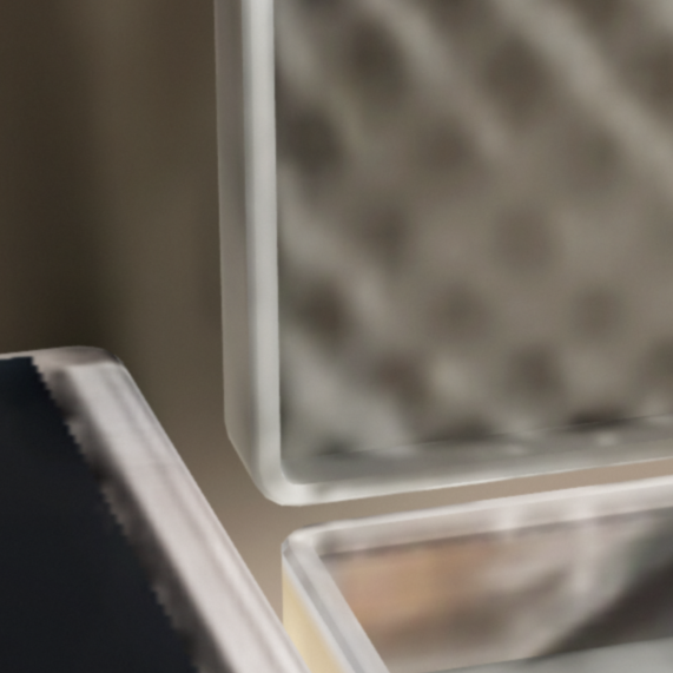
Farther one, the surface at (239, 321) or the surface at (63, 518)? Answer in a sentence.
I think the surface at (239, 321).
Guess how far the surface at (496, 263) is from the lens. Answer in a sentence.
Its depth is about 80.2cm.
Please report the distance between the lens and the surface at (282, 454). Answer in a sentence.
It's about 80.8cm away.
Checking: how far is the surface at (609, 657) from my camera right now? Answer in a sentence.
It's roughly 81.9cm from the lens.
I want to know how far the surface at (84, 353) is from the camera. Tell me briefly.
76.7cm, roughly.
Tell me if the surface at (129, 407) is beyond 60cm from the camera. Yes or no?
yes
